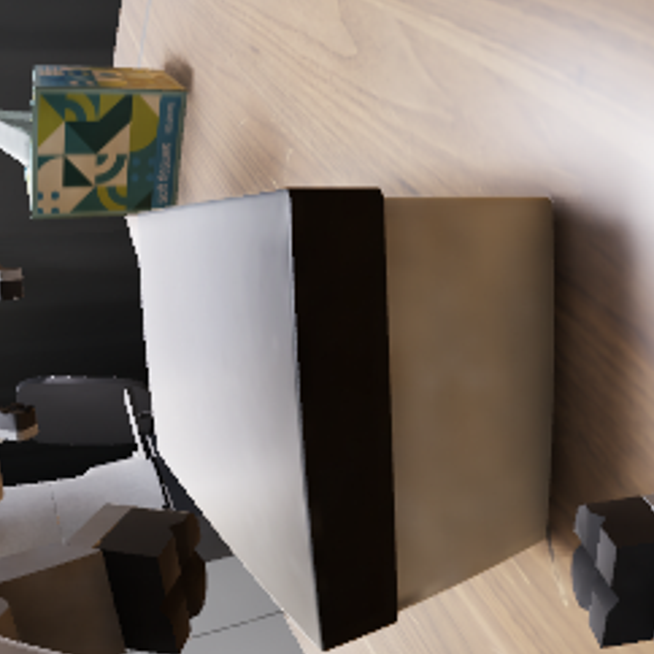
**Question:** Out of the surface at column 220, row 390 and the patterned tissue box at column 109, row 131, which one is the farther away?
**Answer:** the patterned tissue box at column 109, row 131

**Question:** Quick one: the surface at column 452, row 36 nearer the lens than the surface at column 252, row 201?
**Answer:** no

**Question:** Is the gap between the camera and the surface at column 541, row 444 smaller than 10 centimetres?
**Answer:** no

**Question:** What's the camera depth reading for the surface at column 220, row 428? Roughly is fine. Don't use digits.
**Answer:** seventeen centimetres

